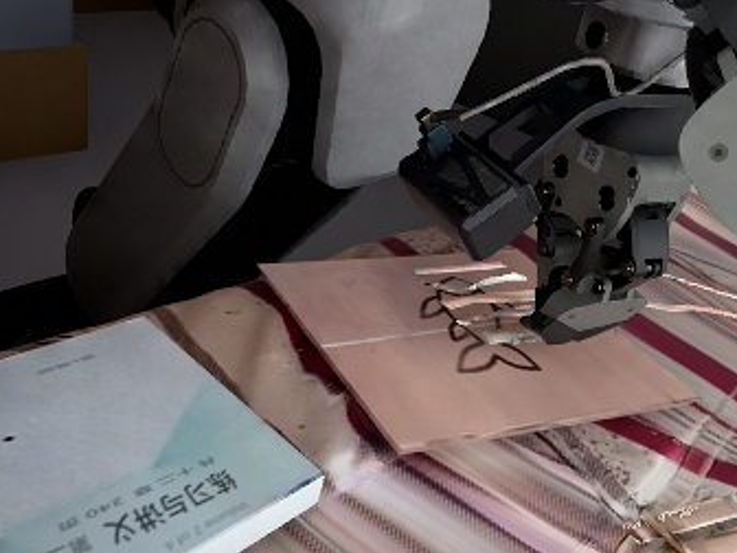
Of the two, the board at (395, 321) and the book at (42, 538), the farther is the board.
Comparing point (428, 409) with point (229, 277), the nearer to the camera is point (428, 409).
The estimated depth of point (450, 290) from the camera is 55.9 cm.
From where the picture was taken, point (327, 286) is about 54.0 cm away.
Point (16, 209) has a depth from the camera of 212.8 cm.
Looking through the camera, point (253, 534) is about 34.6 cm away.
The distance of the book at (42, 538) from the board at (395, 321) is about 26.1 cm.
